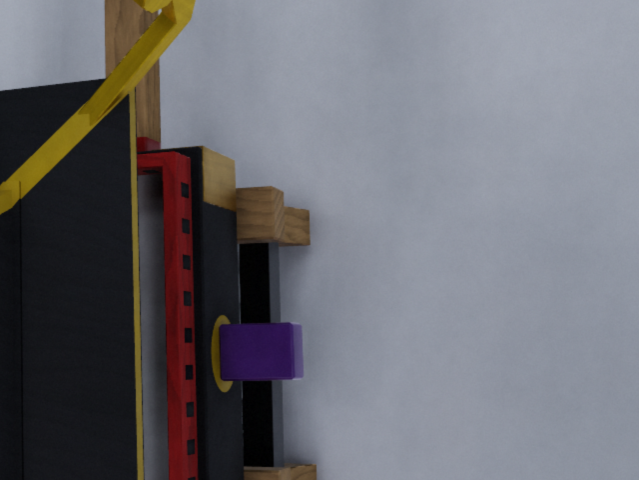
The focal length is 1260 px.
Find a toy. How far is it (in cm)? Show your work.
Position in the image: (285, 350)
Edge pixels: (219, 353), (302, 350)
Span in pixels = √((302 − 219)² + (353 − 350)²) = 83 px
Real span ≈ 2.3 cm
Distance from the camera = focal length × real span / span in pixels = 1260 × 2.3 / 83 = 34.9 cm
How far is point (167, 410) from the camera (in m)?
0.349
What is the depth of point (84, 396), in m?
0.285
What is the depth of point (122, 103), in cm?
29.3
